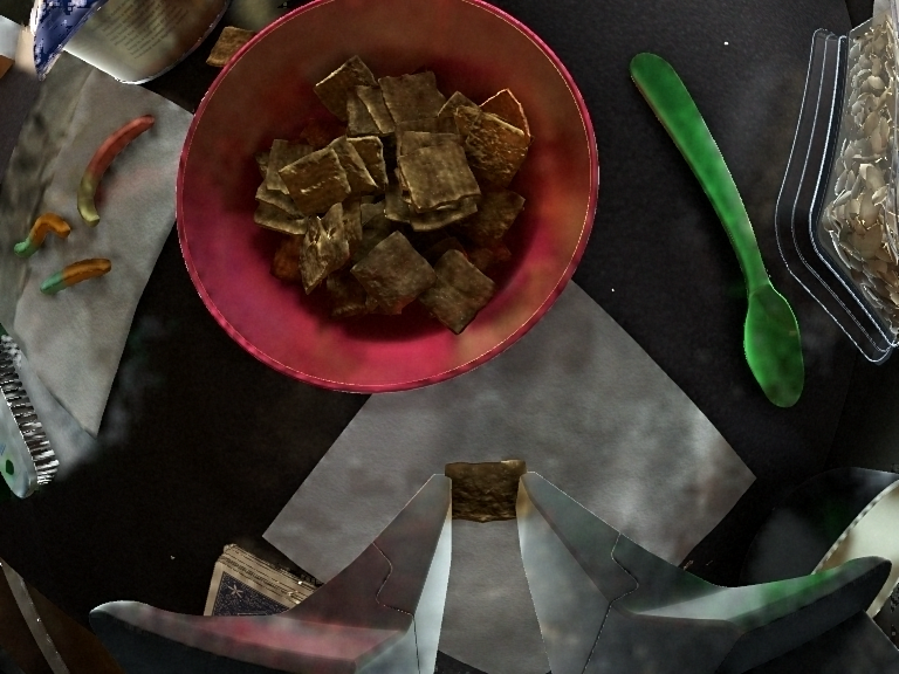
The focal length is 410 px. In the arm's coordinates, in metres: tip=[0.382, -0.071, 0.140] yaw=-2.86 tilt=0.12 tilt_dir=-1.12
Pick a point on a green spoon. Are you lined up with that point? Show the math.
Green spoon: pixel (769, 352)
Where the gripper would land: (474, 423)
Offset right in the image ≈ 0.129 m
Offset up in the image ≈ 0.025 m
Image right, in the arm's axes = (cos(yaw), sin(yaw)) = (cos(-2.86), sin(-2.86)) = (-0.961, -0.278)
Image up, in the arm's axes = (-sin(yaw), cos(yaw)) = (0.278, -0.961)
Move = offset right × image right + offset up × image up = 0.129 × (-0.961, -0.278) + 0.025 × (0.278, -0.961) = (-0.117, -0.060) m
Target = tip + move = (0.382, -0.071) + (-0.117, -0.060) = (0.265, -0.131) m
Distance to move = √((-0.117)² + (-0.060)²) = 0.131 m
Lined up (within 0.02 m)? 0.131 ≥ 0.02, so no
